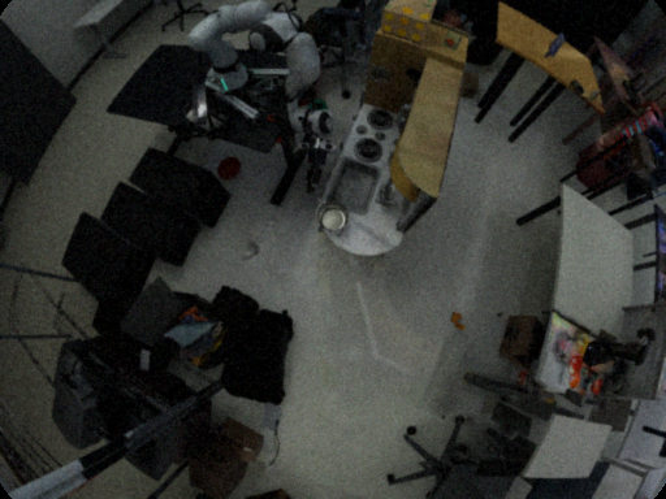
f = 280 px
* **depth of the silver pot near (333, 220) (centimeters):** 118
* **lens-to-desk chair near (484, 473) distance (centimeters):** 86
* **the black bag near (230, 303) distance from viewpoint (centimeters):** 129
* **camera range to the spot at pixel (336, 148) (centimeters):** 106
